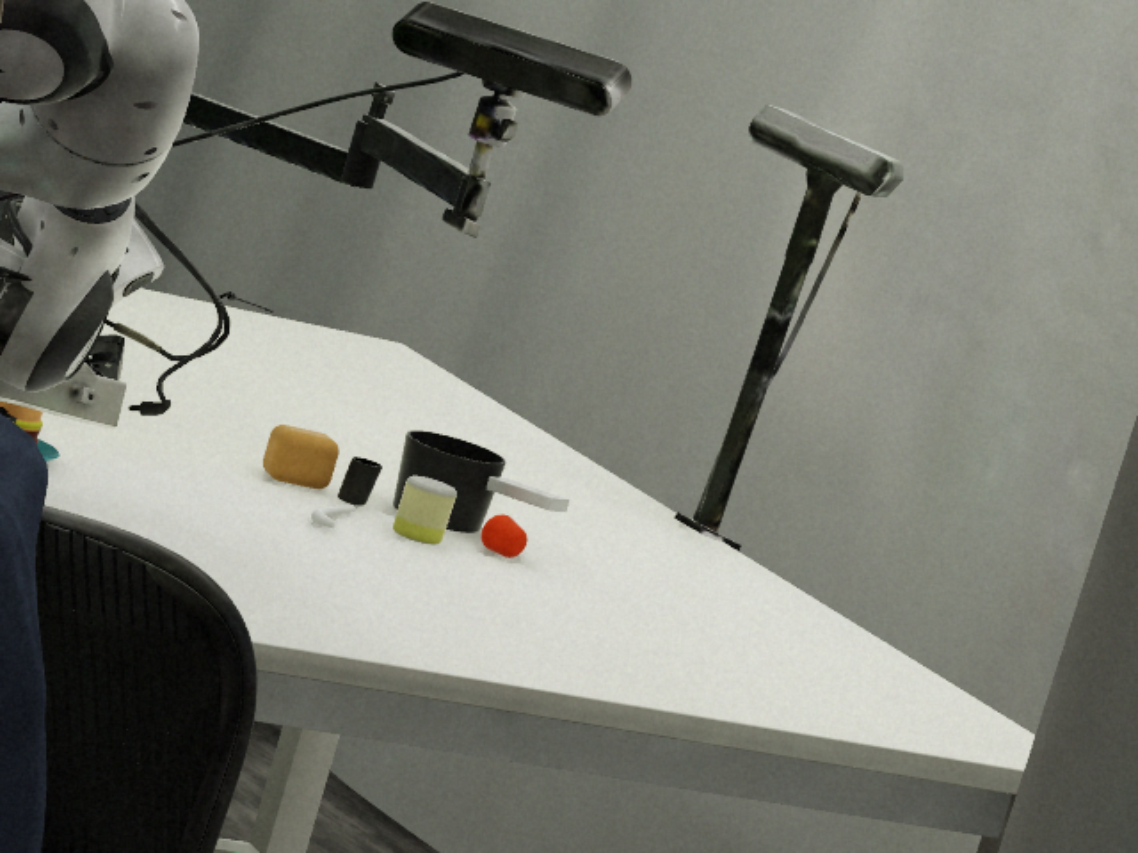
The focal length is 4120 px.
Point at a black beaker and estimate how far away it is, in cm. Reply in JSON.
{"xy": [365, 470], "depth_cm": 368.8}
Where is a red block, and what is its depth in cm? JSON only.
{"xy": [502, 537], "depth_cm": 365.0}
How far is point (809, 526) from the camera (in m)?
5.075
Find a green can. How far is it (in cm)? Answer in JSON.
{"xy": [411, 521], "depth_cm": 361.2}
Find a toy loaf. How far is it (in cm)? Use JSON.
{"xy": [313, 470], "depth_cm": 370.3}
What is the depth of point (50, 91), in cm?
277.0
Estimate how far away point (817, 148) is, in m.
4.028
